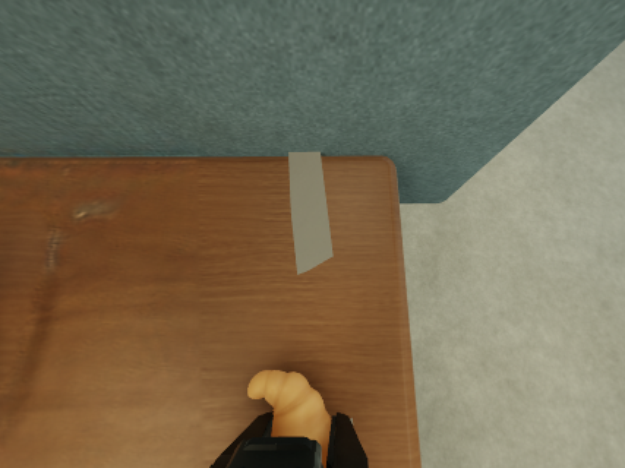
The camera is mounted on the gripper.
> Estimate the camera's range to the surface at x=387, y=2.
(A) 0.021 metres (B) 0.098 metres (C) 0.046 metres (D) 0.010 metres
(B)
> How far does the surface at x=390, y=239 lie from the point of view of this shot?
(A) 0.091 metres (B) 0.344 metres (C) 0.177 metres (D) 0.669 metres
(C)
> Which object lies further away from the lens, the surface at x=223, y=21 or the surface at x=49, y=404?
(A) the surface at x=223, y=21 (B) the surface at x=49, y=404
(B)
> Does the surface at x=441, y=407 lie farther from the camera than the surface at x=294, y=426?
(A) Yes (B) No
(A)
